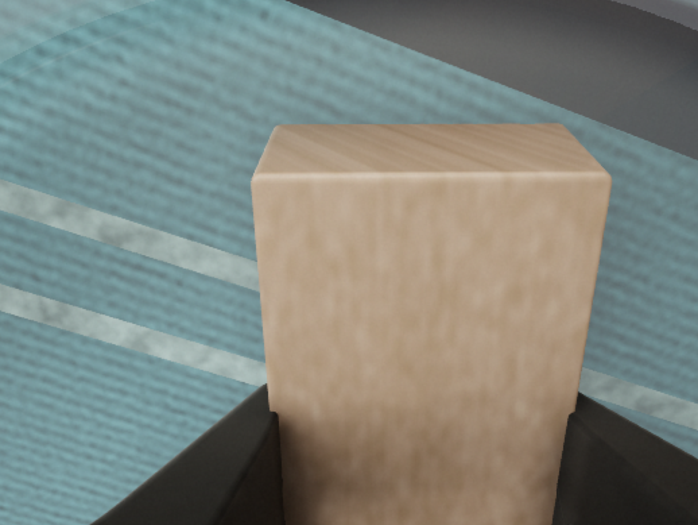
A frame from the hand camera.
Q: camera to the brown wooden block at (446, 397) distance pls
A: Roughly 6.1 cm.
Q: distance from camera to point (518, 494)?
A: Roughly 6.5 cm.
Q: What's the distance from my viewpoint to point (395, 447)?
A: Roughly 6.3 cm.
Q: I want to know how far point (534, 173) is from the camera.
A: Roughly 5.2 cm.
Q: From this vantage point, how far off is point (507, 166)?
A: Roughly 5.3 cm.
